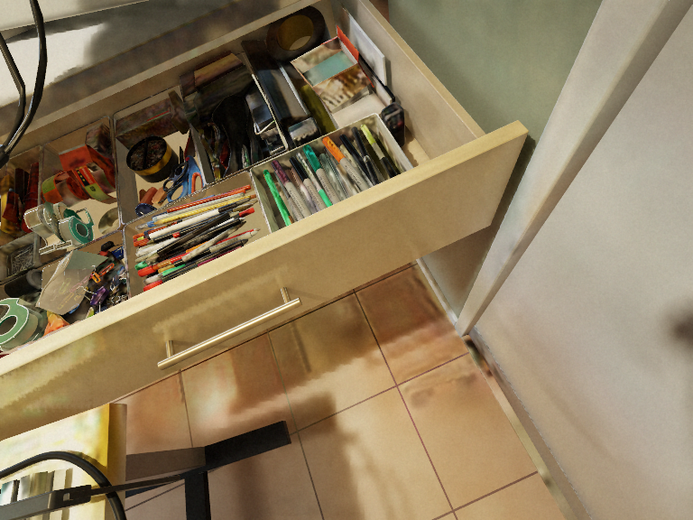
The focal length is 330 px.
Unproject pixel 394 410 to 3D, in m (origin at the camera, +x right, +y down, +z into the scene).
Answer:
(0.154, 0.479, 1.068)

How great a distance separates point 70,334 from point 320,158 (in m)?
0.41

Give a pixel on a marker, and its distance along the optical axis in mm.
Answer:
(304, 175), 530 mm

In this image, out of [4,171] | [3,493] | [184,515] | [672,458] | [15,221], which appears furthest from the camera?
[184,515]

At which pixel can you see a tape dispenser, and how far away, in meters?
(23, 324), 0.464 meters

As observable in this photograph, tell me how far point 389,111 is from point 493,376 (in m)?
0.87

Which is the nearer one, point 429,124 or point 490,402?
point 429,124

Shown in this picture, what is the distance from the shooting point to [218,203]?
549 millimetres

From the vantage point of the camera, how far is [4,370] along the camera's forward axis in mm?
351

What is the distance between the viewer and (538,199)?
404 mm

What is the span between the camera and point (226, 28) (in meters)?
0.51

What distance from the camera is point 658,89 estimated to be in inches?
10.04

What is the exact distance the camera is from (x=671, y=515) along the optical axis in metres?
0.48

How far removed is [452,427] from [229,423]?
733 millimetres

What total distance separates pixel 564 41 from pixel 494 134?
9.3 cm

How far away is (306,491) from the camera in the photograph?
3.345ft

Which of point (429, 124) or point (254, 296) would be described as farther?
point (429, 124)

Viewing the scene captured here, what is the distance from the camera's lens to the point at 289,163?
0.57 m

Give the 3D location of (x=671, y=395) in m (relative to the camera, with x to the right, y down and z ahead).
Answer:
(0.367, 0.153, 0.378)

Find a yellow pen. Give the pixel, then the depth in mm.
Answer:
(239, 196), 549 mm
